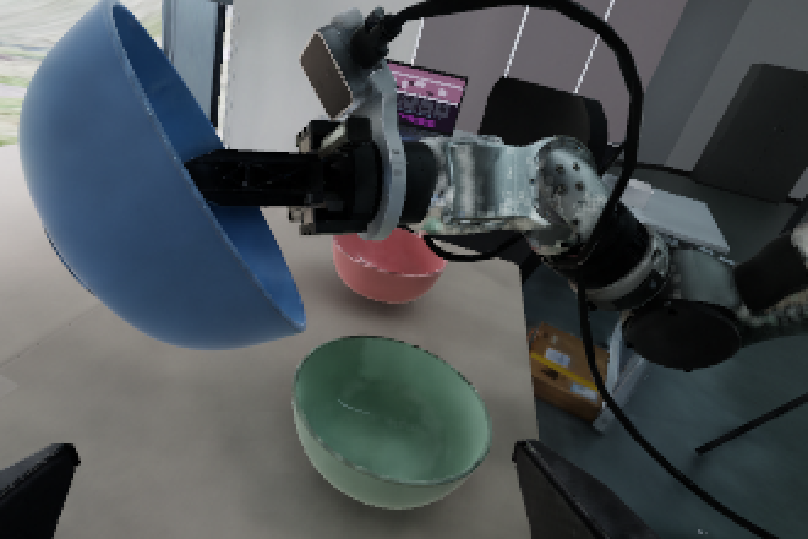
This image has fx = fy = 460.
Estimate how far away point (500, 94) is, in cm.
118.5
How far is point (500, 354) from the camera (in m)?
0.484
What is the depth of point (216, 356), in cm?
39.2
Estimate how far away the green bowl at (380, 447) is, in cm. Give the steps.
Real span ≈ 13.1 cm
Edges: (314, 348), (455, 488)
Apparent span = √((455 − 314)² + (488 − 348)²) = 199 px
Depth = focal length × real span / apparent span = 460 × 13.1 / 199 = 30.3 cm
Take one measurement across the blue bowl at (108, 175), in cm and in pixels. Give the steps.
Real span ≈ 10.0 cm
Edges: (54, 44), (223, 349)
Apparent span = √((223 − 54)² + (349 − 44)²) = 349 px
